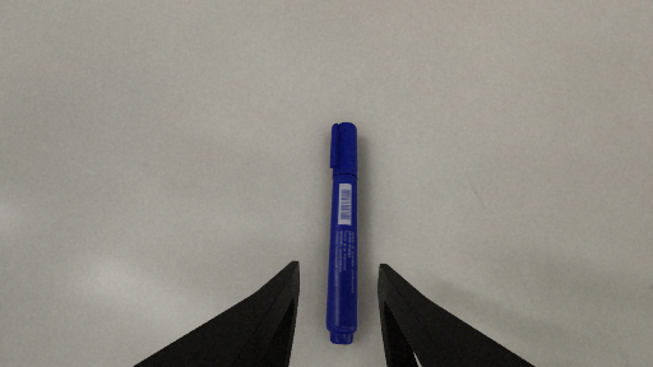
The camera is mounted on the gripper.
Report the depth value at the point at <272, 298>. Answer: 7.1 centimetres
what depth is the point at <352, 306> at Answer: 13.4 centimetres
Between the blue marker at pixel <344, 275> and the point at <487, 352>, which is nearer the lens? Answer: the point at <487, 352>
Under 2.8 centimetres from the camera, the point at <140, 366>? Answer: no
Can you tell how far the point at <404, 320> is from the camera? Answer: 7.1 centimetres
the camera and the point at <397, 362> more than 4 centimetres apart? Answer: yes
